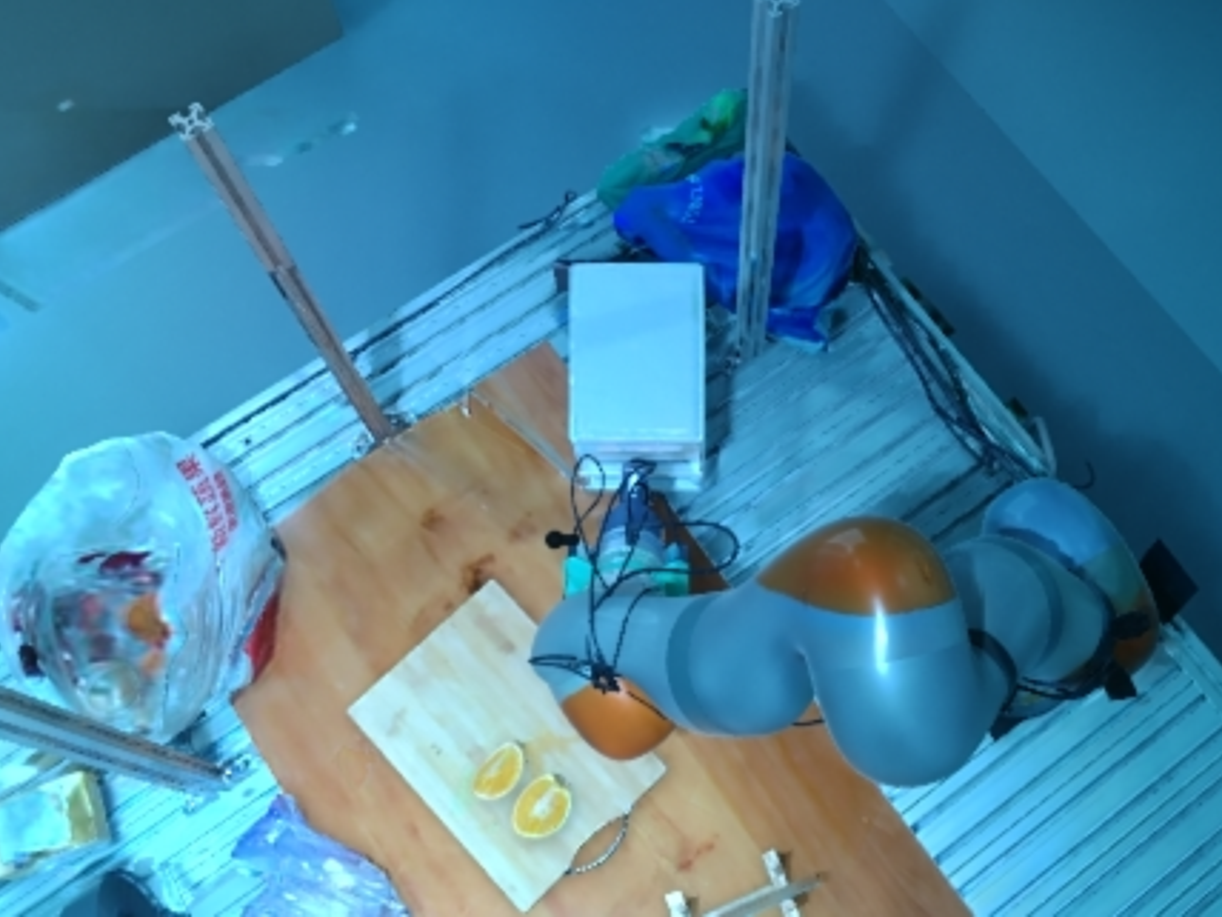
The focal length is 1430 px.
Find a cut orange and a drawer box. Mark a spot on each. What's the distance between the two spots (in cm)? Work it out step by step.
Cut orange: at (552, 798), depth ≈ 170.7 cm
Drawer box: at (609, 375), depth ≈ 175.8 cm
Gap in the image plane ≈ 50.8 cm
Depth gap = 175.8 − 170.7 = 5.1 cm
Distance = √(gap in the image plane² + depth gap²) = √(50.8² + 5.1²) = 51.1 cm
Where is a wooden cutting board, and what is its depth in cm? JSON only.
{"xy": [423, 704], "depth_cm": 178.0}
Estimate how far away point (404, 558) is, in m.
1.865
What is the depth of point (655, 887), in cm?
172.0
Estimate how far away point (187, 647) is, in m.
1.708
